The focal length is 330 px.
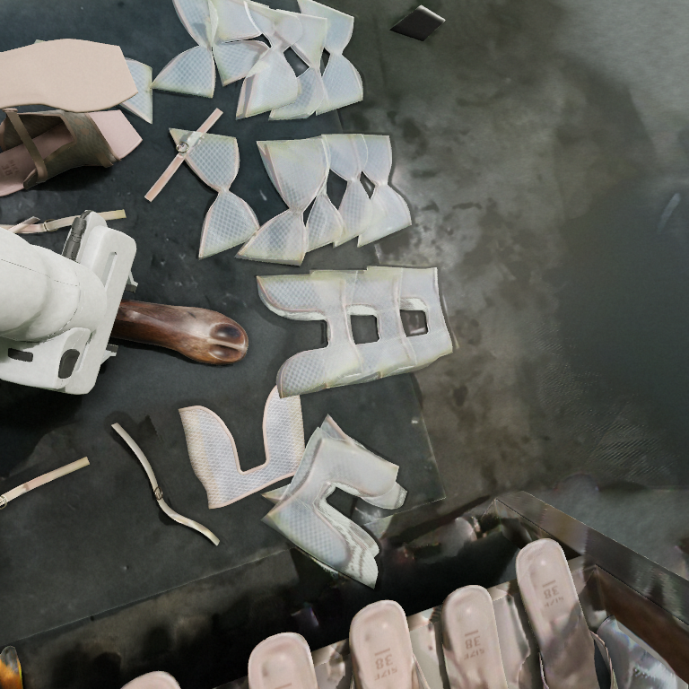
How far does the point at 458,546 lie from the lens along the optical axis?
1.943ft

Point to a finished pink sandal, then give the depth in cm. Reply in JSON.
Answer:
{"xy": [544, 586], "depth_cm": 37.6}

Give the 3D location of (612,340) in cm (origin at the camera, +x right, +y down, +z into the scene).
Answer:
(53.8, -0.8, 66.4)

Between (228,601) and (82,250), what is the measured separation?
55.1 centimetres

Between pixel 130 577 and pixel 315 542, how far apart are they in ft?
0.938

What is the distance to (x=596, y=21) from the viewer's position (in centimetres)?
70.3

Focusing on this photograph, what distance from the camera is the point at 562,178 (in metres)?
0.668

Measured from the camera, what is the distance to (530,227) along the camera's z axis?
0.651 meters

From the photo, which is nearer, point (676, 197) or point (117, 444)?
point (117, 444)

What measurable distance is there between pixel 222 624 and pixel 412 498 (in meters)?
0.364

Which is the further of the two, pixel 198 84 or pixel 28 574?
pixel 198 84

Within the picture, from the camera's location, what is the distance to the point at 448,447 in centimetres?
60.0

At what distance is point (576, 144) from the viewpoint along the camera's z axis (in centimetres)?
67.8

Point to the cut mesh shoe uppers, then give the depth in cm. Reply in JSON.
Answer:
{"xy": [416, 287], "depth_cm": 60.4}

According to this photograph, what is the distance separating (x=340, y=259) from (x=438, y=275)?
0.609 ft

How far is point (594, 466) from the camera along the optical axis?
2.106ft

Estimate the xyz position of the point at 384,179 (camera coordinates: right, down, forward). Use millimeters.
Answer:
(74, -303, 608)

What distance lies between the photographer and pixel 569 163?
0.673 metres

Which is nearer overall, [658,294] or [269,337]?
[269,337]
